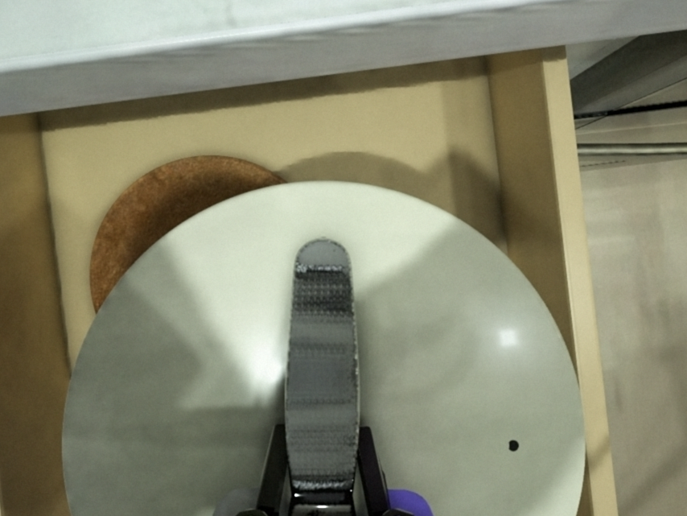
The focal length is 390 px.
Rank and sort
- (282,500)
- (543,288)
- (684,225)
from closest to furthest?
(282,500) < (543,288) < (684,225)

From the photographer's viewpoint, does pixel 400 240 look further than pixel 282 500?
Yes

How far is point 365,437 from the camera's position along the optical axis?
14.0 centimetres

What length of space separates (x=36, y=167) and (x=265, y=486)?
0.991 ft

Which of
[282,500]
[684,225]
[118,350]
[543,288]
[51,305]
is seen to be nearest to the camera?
[282,500]

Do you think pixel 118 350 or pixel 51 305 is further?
pixel 51 305

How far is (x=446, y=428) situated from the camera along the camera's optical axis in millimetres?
155

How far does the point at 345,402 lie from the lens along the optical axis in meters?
0.133

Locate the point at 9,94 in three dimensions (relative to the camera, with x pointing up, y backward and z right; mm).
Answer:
(59, -131, -120)

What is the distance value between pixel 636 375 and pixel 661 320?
0.527 ft

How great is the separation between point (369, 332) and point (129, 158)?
0.250 m

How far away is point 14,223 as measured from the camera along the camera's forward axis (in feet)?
0.849

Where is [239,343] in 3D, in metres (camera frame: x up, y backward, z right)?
(-0.032, -0.149, -0.040)

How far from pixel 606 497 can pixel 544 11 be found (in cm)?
26.5

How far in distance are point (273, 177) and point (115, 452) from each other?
7.90 inches

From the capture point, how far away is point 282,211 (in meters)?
0.151

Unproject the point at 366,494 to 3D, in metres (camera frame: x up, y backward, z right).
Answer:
(-0.068, -0.117, 0.006)

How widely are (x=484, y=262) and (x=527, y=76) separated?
0.159 meters

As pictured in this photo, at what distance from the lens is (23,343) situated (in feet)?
0.852

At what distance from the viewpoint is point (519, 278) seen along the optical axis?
15.7 cm

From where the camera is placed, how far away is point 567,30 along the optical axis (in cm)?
14.4

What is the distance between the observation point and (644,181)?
1.083 meters

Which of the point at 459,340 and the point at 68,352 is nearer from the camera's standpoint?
the point at 459,340
